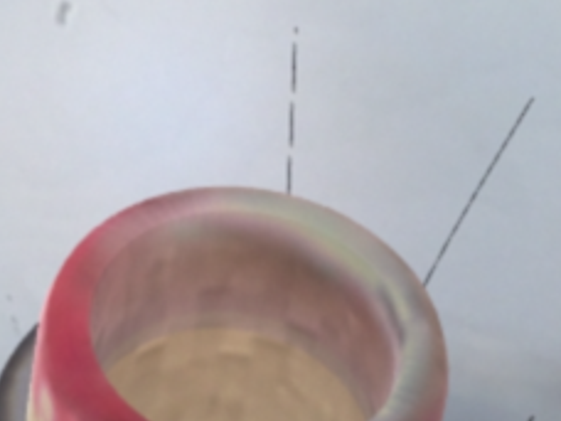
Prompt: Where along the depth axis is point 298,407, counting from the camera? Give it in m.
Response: Approximately 0.163 m

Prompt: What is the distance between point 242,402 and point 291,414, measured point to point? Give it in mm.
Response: Approximately 6 mm

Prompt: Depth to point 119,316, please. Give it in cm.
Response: Approximately 14.5 cm

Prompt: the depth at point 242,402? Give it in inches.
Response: Approximately 6.6 in

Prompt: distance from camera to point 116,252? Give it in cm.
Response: Approximately 13.7 cm

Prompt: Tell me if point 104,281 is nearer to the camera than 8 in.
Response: Yep

